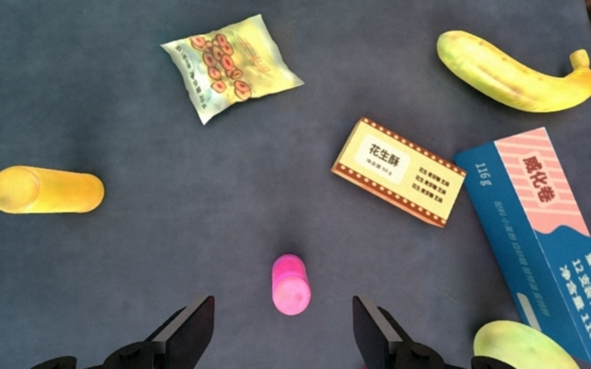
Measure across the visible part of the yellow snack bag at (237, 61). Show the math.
Physical span: about 10.5 cm
Edges: (184, 83), (277, 46)
Span in pixels = sqrt((277 - 184)^2 + (83 - 46)^2) = 100 px
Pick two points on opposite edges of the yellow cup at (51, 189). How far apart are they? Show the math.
Physical span: about 3.3 cm
Edges: (51, 170), (51, 211)
Span in pixels = 211 - 170 = 41 px
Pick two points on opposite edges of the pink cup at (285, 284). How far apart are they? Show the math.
Physical span: about 2.7 cm
Edges: (272, 285), (308, 284)
Span in pixels = sqrt((308 - 272)^2 + (285 - 284)^2) = 36 px
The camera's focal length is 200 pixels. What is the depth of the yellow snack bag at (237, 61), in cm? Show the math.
Distance = focal length * physical span / span in pixels = 200 * 10.5 / 100 = 21.0 cm
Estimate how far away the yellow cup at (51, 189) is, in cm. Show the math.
Distance = focal length * physical span / span in pixels = 200 * 3.3 / 41 = 16.1 cm
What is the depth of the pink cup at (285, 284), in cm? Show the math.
Distance = focal length * physical span / span in pixels = 200 * 2.7 / 36 = 15.0 cm
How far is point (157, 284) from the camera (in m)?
0.19
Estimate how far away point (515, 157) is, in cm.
18.5
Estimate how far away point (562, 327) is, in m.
0.18
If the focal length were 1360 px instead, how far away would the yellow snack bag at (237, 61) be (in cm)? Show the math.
Distance = focal length * physical span / span in pixels = 1360 * 10.5 / 100 = 142.8 cm
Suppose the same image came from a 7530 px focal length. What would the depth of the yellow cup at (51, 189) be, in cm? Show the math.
Distance = focal length * physical span / span in pixels = 7530 * 3.3 / 41 = 606.1 cm
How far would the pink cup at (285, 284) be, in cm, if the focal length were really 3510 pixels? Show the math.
Distance = focal length * physical span / span in pixels = 3510 * 2.7 / 36 = 263.2 cm
